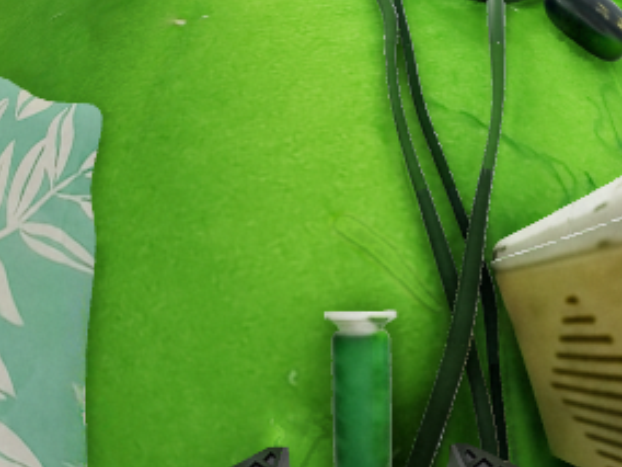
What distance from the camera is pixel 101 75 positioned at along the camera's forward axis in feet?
0.484

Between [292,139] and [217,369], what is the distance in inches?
3.33

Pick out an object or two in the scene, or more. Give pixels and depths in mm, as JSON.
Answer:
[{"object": "green thread spool", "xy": [360, 428], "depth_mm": 100}, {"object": "black cord", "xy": [412, 69], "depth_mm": 144}, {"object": "dark cord", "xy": [463, 321], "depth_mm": 112}, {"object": "black earbud case", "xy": [596, 31], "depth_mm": 138}]

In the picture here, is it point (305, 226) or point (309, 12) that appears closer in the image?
point (305, 226)

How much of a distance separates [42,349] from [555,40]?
27.0 centimetres

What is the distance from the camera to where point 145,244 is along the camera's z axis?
0.131 meters

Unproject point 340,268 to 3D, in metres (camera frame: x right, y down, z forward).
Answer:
(0.010, 0.012, 0.129)

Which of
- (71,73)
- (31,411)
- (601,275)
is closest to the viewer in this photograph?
(601,275)

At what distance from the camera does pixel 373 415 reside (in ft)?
0.330

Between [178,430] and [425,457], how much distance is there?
0.081 m

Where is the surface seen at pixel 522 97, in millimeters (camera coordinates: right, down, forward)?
(93, -60, 148)

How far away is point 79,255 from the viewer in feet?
0.413

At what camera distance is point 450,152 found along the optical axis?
140mm

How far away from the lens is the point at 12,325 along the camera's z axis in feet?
0.385

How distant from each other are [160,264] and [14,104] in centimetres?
11.3

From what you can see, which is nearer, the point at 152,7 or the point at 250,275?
the point at 250,275

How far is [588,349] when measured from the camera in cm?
7.7

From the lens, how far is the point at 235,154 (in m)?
0.139
